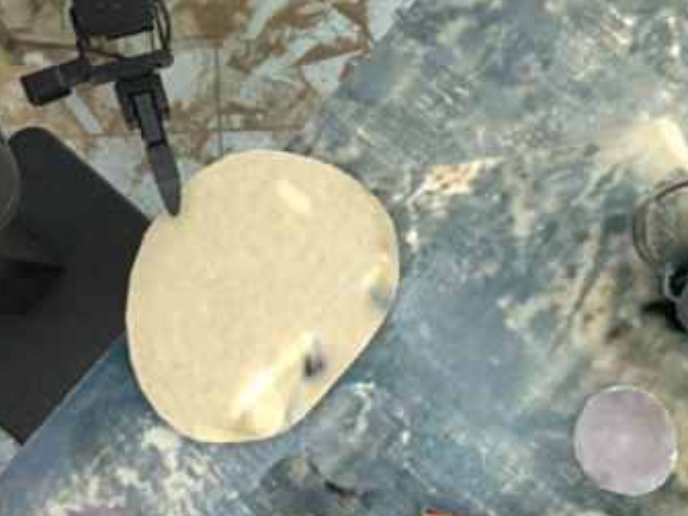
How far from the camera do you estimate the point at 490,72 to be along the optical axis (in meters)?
0.823

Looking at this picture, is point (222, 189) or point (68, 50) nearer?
point (222, 189)

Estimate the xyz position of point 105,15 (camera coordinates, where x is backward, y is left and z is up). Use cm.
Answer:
(-63.0, 25.1, 25.5)

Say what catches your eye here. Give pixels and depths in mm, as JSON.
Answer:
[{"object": "pale pinkish sanding disc", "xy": [615, 433], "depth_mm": 811}, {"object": "round wooden board", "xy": [314, 263], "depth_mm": 749}]

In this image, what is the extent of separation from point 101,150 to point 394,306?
1.287 m

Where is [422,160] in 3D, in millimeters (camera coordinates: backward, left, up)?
(-801, -95, 122)

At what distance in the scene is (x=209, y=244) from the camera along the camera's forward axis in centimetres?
73.1

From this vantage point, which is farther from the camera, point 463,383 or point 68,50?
point 68,50

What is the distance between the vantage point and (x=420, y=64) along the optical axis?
810 mm

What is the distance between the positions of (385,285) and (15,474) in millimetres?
482

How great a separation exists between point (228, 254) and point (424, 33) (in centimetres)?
37.9

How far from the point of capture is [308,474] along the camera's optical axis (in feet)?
2.473

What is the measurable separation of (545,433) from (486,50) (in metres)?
0.479

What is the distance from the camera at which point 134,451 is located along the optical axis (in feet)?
2.377

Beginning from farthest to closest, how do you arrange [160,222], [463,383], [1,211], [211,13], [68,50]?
[211,13]
[68,50]
[463,383]
[160,222]
[1,211]

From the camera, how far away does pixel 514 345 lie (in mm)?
802

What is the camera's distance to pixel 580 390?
0.811 m

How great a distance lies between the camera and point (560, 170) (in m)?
0.827
